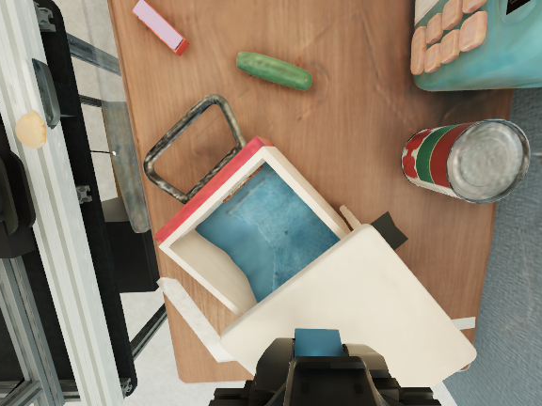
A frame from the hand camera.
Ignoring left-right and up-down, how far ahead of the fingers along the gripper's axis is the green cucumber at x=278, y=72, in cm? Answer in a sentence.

The along-axis distance from the fingertips to the green cucumber at x=278, y=72 works out to 7.3 cm.

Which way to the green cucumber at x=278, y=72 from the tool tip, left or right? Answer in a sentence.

Measured against the claw, the green cucumber at x=278, y=72 lies left.

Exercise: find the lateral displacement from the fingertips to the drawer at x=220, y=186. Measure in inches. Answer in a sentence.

The horizontal offset in the image from the tool tip to the drawer at x=220, y=186 is 2.8 in left.

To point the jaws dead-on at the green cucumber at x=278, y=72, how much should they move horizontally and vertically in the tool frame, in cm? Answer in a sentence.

The in-plane displacement from the gripper axis to the green cucumber at x=278, y=72 amounts to 3.1 cm left and 21.0 cm up.

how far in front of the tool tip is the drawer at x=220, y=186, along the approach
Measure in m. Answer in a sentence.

The drawer at x=220, y=186 lies ahead of the gripper tips, along the gripper axis, by 0.028 m.

